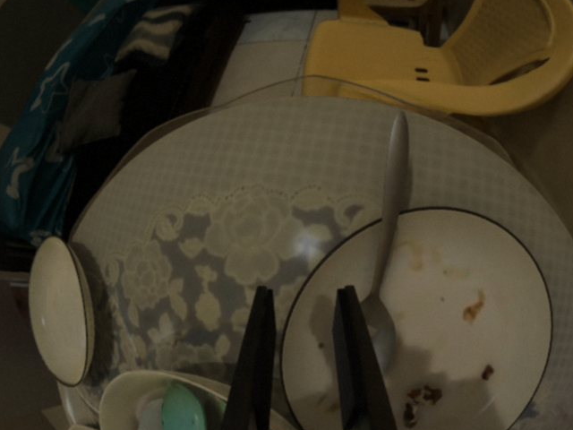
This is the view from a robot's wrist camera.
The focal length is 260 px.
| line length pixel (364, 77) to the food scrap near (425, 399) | 66.1 centimetres |
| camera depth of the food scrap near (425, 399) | 13.9 centimetres |
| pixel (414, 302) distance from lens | 16.5 centimetres |
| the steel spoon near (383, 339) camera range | 16.3 centimetres |
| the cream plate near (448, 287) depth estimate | 16.0 centimetres |
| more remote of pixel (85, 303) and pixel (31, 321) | Pixel (31, 321) |
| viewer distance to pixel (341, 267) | 17.2 centimetres |
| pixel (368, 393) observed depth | 6.0 centimetres |
